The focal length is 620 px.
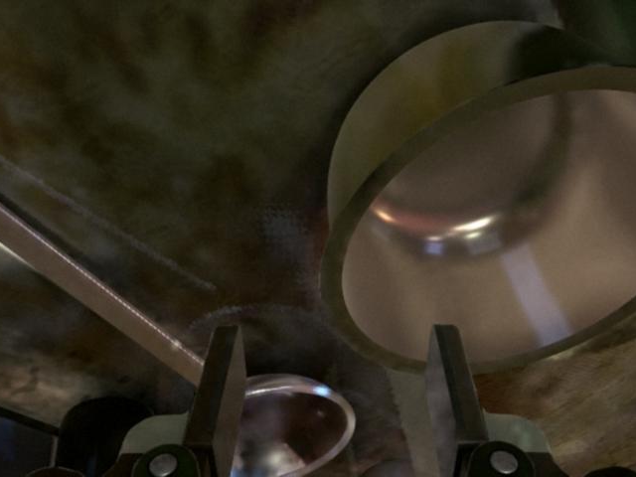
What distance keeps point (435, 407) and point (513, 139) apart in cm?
12.1

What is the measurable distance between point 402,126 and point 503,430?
0.077m

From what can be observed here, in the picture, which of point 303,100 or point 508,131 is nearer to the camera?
point 303,100

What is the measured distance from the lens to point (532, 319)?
225mm

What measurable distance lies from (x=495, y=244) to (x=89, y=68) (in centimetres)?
16.1

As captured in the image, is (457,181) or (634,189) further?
(457,181)

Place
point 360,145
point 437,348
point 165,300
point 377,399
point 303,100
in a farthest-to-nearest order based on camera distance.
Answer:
point 377,399 → point 165,300 → point 303,100 → point 360,145 → point 437,348

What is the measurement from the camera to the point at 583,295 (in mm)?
219

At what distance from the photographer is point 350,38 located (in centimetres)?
19.0

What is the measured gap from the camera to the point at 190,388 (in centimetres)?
30.6

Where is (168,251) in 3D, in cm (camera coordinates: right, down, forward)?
(-5.8, 0.5, 24.0)

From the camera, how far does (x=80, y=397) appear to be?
0.297 metres

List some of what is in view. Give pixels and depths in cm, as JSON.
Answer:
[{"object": "deep round bowl", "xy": [528, 156], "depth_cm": 23.3}]

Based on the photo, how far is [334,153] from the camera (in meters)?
0.191

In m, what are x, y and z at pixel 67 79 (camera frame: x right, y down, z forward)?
(-0.074, -0.047, 0.185)

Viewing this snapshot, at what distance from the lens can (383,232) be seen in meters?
0.239

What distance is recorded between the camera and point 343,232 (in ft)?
0.524

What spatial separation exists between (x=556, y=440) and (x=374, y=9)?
0.352m
